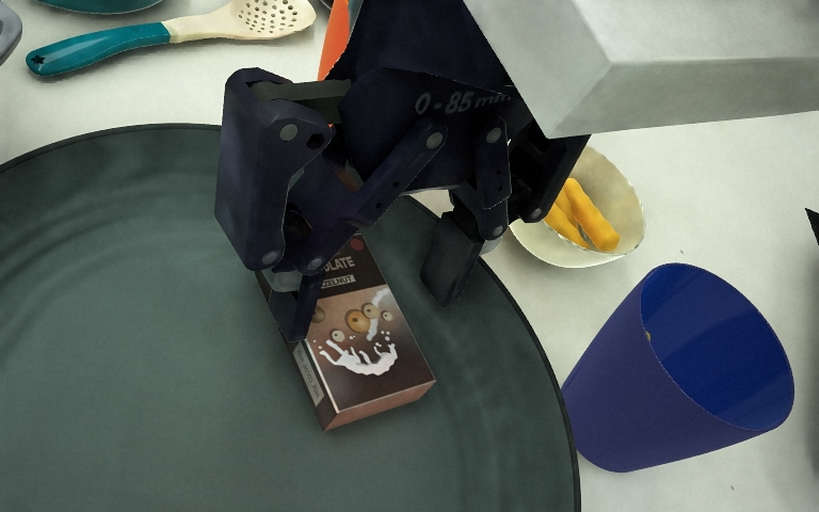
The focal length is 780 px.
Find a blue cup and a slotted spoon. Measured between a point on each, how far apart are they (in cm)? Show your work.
Blue cup: pixel (688, 368), depth ≈ 36.7 cm
Slotted spoon: pixel (93, 49), depth ≈ 36.0 cm
Offset in the image plane ≈ 31.5 cm
Depth offset = 36.7 - 36.0 = 0.7 cm
Straight-line distance = √(offset in the image plane² + depth offset²) = √(31.5² + 0.7²) = 31.5 cm
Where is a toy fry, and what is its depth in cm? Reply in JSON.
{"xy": [578, 204], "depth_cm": 42.2}
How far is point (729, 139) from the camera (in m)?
0.597
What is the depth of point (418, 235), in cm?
35.5
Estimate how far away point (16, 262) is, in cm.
28.4
